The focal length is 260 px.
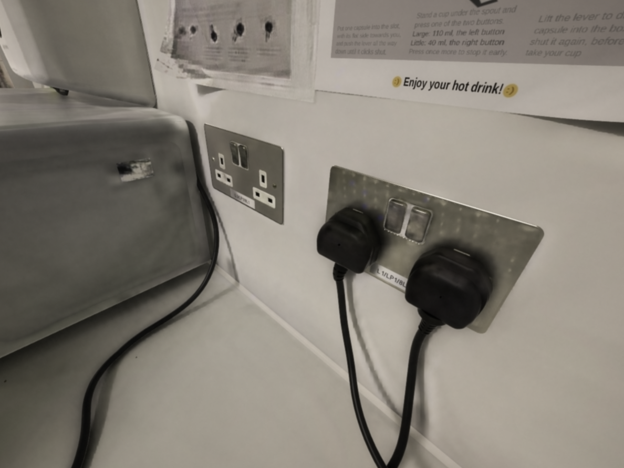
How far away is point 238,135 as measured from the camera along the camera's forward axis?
0.948ft

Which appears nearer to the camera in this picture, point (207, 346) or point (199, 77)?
point (199, 77)

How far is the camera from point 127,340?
1.125 ft

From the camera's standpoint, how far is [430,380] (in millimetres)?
238

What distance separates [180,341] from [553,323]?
0.38 m

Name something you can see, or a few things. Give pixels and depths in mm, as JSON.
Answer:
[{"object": "wall socket", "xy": [268, 176], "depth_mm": 281}, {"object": "black plug", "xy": [446, 279], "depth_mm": 168}, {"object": "power cable", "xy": [77, 460], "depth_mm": 234}, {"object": "black power cord", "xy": [345, 335], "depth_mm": 257}, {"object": "paper towel dispenser", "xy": [58, 14], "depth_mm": 293}]

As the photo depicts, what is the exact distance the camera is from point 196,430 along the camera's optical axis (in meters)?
0.27

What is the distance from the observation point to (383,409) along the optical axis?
294mm

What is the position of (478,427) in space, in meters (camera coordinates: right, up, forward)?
(0.137, -0.159, 0.222)

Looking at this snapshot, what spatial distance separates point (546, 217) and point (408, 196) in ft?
0.24

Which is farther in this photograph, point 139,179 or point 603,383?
point 139,179

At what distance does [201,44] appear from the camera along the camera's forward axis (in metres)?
0.27

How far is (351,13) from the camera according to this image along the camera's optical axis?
0.17m

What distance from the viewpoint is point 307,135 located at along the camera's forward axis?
22.8cm

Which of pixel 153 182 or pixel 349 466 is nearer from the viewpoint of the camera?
pixel 349 466

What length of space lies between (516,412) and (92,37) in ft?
1.89

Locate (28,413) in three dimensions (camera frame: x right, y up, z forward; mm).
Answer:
(-289, -182, 267)

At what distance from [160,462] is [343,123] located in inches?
13.32
